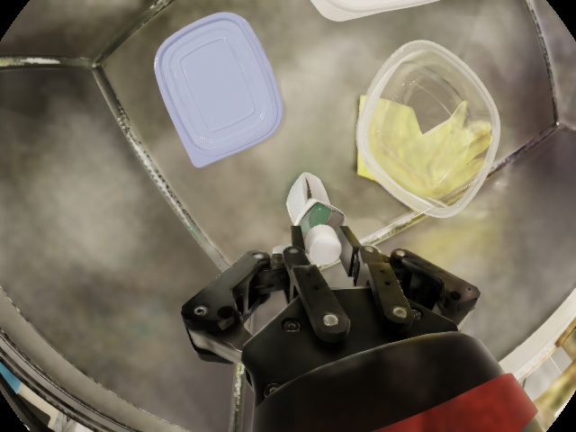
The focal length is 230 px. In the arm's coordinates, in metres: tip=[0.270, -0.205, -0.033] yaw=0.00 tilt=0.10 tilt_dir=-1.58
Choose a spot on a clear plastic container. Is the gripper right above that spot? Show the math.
Clear plastic container: at (416, 95)
Spot straight below the gripper: (312, 219)
Offset right in the picture ≈ 0.126 m
Offset up in the picture ≈ 0.125 m
Picture right, in the arm's axes = (cos(yaw), sin(yaw)) = (cos(0.00), sin(0.00)) = (1.000, 0.000)
Picture up, in the arm's axes = (-sin(yaw), cos(yaw)) = (0.000, 1.000)
Move = offset right · picture right + offset up · picture up = 0.126 · (1.000, 0.000) + 0.125 · (0.000, 1.000) = (0.126, 0.125) m
Goal = tip + move = (0.270, -0.205) + (0.126, 0.125) = (0.396, -0.080) m
Distance to move = √(0.126² + 0.125²) = 0.177 m
Lined up (within 0.02 m)? 0.177 ≥ 0.02, so no
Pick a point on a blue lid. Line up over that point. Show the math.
Blue lid: at (227, 88)
Spot straight below the gripper: (312, 219)
Offset right in the picture ≈ -0.085 m
Offset up in the picture ≈ 0.116 m
Picture right, in the arm's axes = (cos(yaw), sin(yaw)) = (cos(0.00), sin(0.00)) = (1.000, 0.000)
Picture up, in the arm's axes = (-sin(yaw), cos(yaw)) = (0.000, 1.000)
Move = offset right · picture right + offset up · picture up = -0.085 · (1.000, 0.000) + 0.116 · (0.000, 1.000) = (-0.085, 0.116) m
Goal = tip + move = (0.270, -0.205) + (-0.085, 0.116) = (0.185, -0.089) m
Distance to move = √((-0.085)² + 0.116²) = 0.144 m
Lined up already (within 0.02 m)? 0.144 ≥ 0.02, so no
